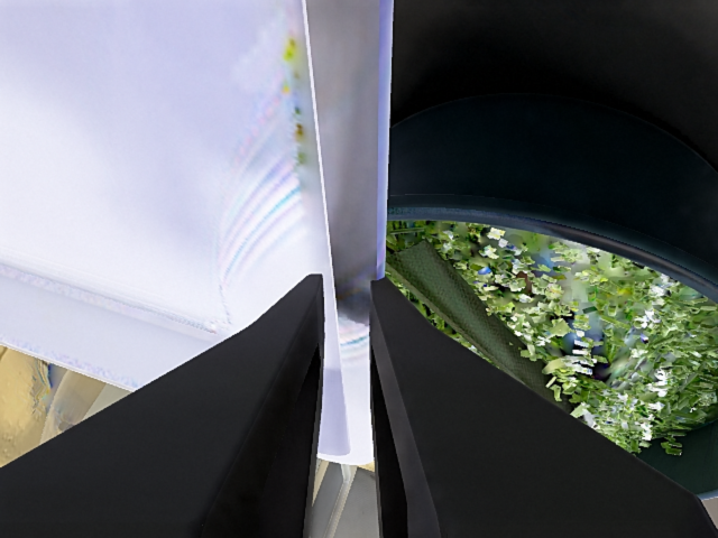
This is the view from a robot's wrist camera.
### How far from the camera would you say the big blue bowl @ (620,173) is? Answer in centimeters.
Approximately 29.3 cm

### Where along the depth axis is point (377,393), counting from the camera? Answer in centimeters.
Approximately 9.7 cm

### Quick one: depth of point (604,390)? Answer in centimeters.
Approximately 35.7 cm

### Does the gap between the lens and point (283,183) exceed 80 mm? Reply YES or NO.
YES

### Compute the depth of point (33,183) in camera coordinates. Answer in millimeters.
Approximately 175 mm

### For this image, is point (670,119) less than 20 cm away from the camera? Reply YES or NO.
NO

